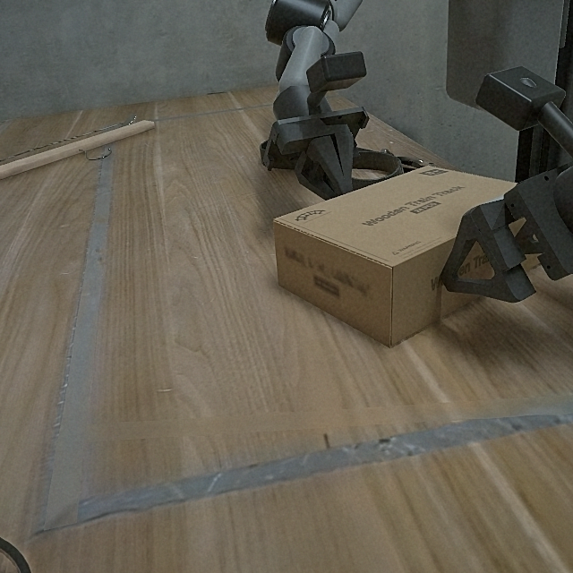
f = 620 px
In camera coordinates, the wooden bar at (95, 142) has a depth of 108.6 cm.
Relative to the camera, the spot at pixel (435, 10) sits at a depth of 148.5 cm.
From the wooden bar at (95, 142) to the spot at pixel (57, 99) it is 42.1 cm.
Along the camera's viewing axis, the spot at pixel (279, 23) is 68.0 cm out.
